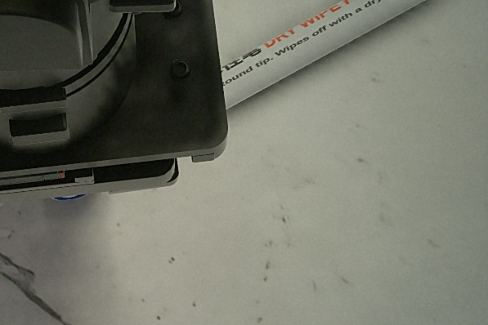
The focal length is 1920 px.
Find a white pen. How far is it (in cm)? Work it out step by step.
Position in the image: (314, 38)
Opposite edges: (306, 20), (325, 54)
Apparent size = sqrt((325 - 306)**2 + (54 - 20)**2) = 39 px
True size ~ 1.3 cm
Depth = focal length * true size / apparent size = 1920 * 1.3 / 39 = 64.0 cm
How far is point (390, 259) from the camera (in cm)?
62.3
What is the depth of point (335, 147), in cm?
63.1
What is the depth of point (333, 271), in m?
0.623
